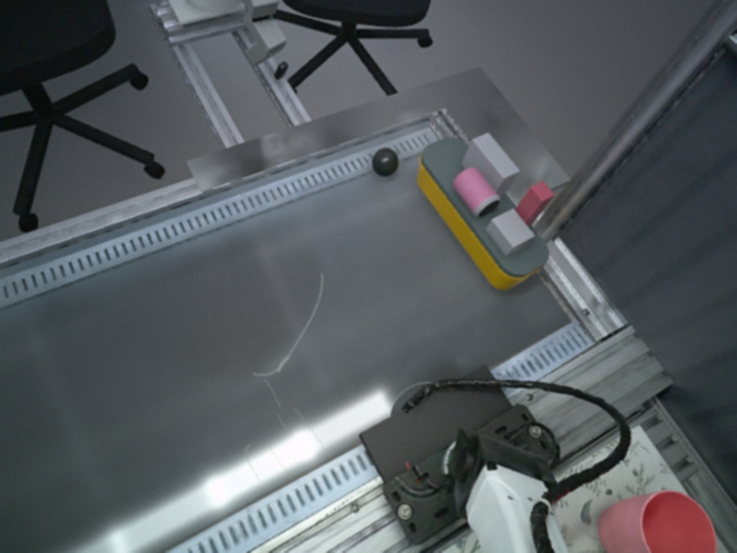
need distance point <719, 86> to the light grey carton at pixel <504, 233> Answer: 261 millimeters
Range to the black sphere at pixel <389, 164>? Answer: 760 millimeters
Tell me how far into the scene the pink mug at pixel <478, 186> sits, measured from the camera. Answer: 678 millimeters
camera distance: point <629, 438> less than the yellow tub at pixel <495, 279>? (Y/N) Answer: Y
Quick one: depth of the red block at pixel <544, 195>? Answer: 642 millimeters
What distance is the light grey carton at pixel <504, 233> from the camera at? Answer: 666 millimeters
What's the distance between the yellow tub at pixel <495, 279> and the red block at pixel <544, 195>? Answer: 129 millimeters
